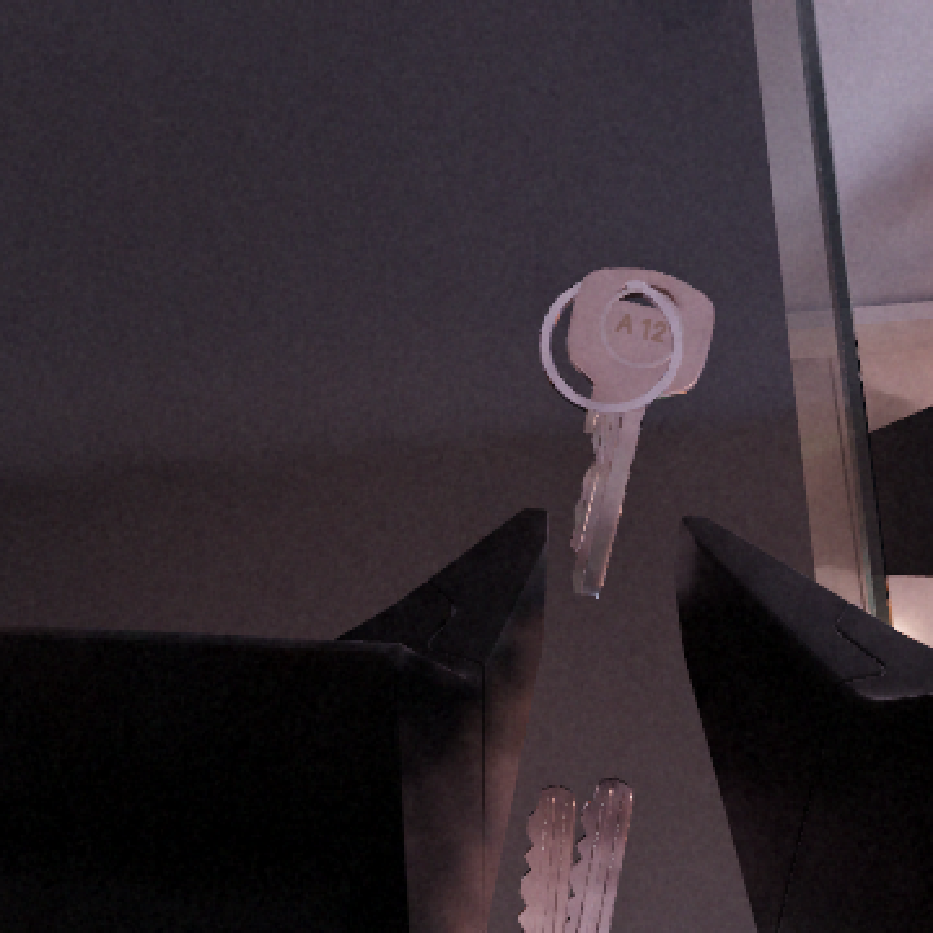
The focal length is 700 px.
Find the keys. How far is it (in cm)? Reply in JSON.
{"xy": [550, 848], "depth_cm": 11.6}
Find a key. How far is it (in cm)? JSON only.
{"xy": [638, 366], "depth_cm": 12.5}
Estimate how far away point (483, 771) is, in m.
0.065
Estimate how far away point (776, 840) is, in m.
0.071
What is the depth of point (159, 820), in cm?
4.2
